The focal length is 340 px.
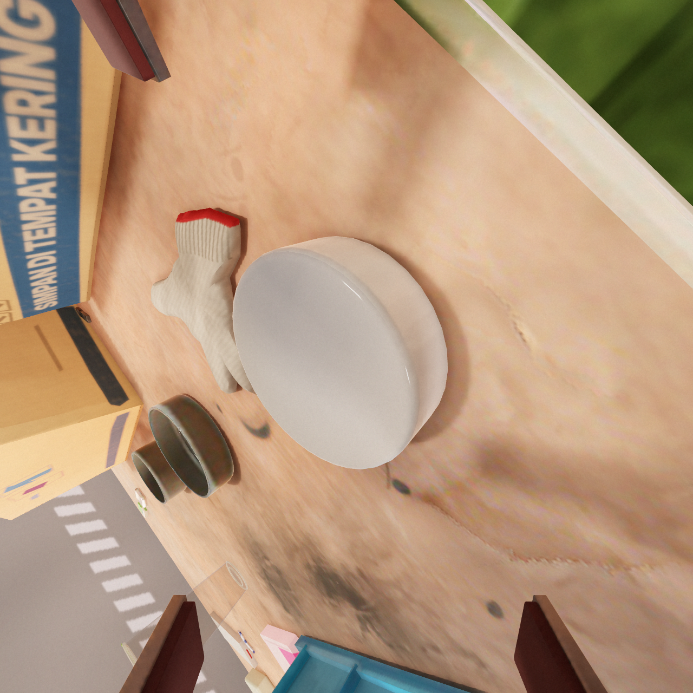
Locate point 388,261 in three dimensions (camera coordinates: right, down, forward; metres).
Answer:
(0.018, -0.037, 0.145)

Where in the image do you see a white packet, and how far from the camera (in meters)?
(226, 629), 0.807 meters

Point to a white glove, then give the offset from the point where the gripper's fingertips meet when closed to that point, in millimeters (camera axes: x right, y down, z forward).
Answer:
[196, 274], offset (-107, -132, 136)

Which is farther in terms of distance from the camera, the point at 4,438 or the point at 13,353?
the point at 13,353

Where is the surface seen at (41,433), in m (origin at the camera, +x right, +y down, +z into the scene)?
(-0.378, 0.109, 0.418)

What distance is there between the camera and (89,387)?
46.2 centimetres

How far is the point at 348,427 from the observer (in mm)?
161

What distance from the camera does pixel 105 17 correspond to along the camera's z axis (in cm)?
7.4

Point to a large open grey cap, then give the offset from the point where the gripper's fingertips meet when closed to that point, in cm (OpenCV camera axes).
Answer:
(168, 420), offset (-22.2, 0.9, 31.6)

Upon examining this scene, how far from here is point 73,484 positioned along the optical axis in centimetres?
67.4

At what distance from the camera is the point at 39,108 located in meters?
0.208

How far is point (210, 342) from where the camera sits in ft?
0.851

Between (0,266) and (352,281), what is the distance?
0.371 meters

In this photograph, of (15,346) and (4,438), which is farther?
(15,346)

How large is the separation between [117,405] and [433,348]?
500 mm

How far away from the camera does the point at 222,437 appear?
0.352 m

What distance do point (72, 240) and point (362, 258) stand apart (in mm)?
340

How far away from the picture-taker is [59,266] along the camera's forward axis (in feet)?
1.156

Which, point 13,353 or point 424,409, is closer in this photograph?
point 424,409
